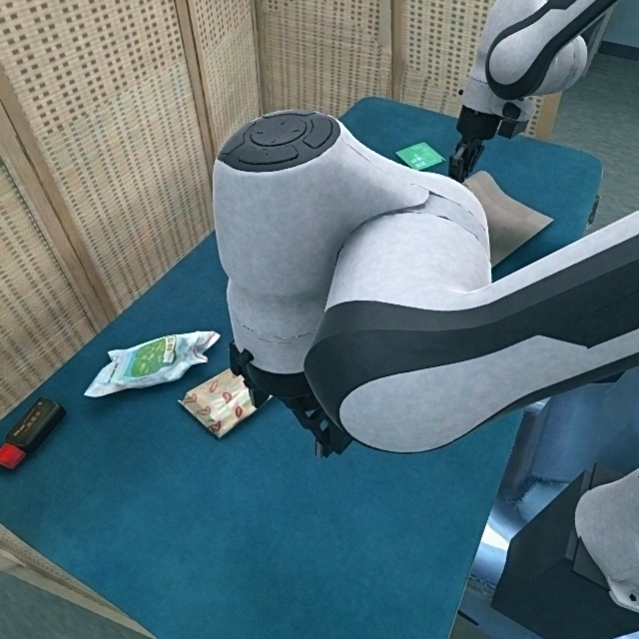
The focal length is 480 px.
In camera coordinates, the small black bottle at (47, 410) has a depth of 731 mm.
Taking depth into account, the spot at pixel (447, 24) and the small black bottle at (47, 410) are 1346 mm apart.
The distance between the lens and the spot at pixel (348, 214) is 281 mm.
Measured from the camera, the farther of the green packet at (414, 160) and the spot at pixel (329, 223) is the green packet at (414, 160).
Seen from the camera, the spot at pixel (182, 116) lies at a depth of 1227 mm.
For the spot at pixel (447, 24) versus the spot at pixel (335, 275), closer to the camera is the spot at pixel (335, 275).
